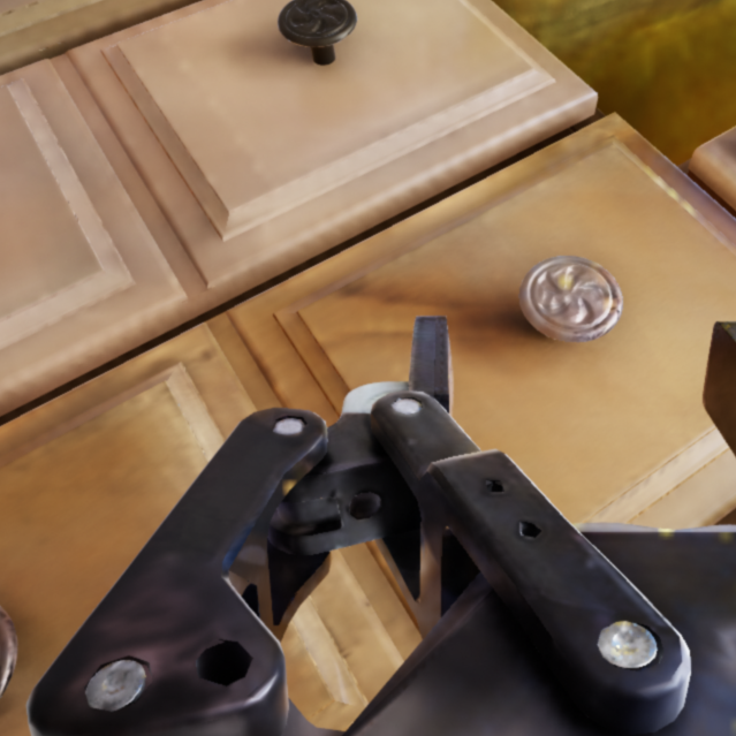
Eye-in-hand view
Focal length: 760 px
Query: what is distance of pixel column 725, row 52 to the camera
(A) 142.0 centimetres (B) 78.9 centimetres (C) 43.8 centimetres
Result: (C) 43.8 centimetres
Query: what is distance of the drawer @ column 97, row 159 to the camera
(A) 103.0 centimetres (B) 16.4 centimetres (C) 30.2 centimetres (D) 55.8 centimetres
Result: (C) 30.2 centimetres
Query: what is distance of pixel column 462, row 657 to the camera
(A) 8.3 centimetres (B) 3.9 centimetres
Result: (A) 8.3 centimetres
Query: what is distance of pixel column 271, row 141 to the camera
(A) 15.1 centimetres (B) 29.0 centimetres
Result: (B) 29.0 centimetres
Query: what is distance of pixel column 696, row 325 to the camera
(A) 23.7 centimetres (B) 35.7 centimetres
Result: (A) 23.7 centimetres
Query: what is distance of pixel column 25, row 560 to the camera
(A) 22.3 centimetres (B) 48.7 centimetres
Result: (A) 22.3 centimetres
